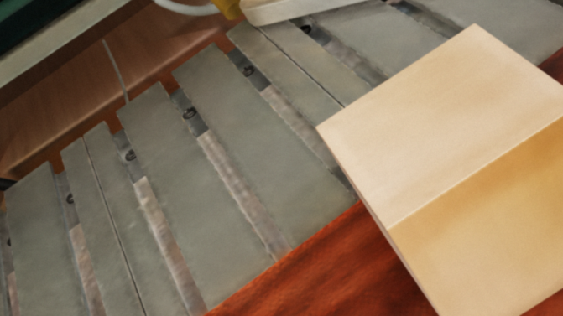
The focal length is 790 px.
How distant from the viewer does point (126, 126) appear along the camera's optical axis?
0.449m

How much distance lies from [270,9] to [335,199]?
0.516 feet

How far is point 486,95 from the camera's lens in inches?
8.61

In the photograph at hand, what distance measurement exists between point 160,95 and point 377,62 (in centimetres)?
14.4

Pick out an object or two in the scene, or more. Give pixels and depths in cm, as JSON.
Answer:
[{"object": "wooden block", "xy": [471, 225], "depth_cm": 20.9}, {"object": "white cable", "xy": [183, 8], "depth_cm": 69.0}]

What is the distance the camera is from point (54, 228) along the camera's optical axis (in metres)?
0.407

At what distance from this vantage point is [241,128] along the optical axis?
1.268ft

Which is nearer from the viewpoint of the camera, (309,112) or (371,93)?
(371,93)

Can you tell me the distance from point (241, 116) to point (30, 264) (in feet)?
0.418

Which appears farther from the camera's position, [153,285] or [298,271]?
[153,285]

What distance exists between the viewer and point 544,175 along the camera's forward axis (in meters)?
0.207

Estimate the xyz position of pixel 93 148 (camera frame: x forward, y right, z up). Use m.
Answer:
(0.449, -0.107, 0.005)

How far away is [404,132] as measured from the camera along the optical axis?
225mm

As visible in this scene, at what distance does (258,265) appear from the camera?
30.9cm

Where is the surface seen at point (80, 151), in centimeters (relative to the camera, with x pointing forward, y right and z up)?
(45.5, -11.6, 0.4)

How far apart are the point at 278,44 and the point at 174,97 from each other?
3.11 inches

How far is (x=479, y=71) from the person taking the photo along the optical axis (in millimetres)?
228

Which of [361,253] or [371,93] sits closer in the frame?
[371,93]
